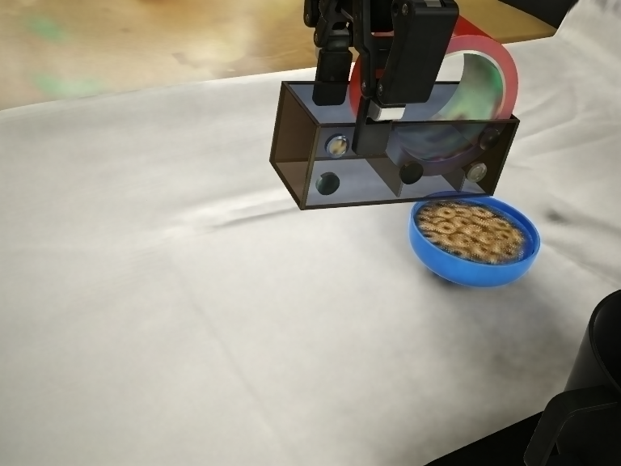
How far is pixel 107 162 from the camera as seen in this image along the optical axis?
25.58 inches

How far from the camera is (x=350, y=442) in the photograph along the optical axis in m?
0.434

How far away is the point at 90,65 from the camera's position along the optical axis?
806 mm

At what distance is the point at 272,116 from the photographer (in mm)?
759

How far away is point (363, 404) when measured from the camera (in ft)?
1.505

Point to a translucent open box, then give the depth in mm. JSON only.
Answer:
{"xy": [445, 164], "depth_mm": 480}

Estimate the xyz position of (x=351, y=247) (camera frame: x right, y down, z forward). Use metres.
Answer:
(0.033, 0.011, 0.592)

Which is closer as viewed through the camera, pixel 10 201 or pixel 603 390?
pixel 603 390

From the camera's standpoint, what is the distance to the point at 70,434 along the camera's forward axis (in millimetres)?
414

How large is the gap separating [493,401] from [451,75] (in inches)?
20.62

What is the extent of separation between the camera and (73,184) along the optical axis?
61.6 cm

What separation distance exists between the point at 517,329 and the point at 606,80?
55.3 cm

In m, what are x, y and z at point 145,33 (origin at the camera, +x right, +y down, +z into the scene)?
(-0.200, -0.242, 0.899)

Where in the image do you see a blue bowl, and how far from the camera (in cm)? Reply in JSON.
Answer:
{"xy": [447, 239], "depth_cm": 55.6}

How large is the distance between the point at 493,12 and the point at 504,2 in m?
0.062

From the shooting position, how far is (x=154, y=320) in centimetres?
49.6

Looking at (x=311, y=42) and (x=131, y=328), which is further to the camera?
(x=311, y=42)

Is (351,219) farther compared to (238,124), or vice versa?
(238,124)

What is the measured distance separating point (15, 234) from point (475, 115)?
0.345m
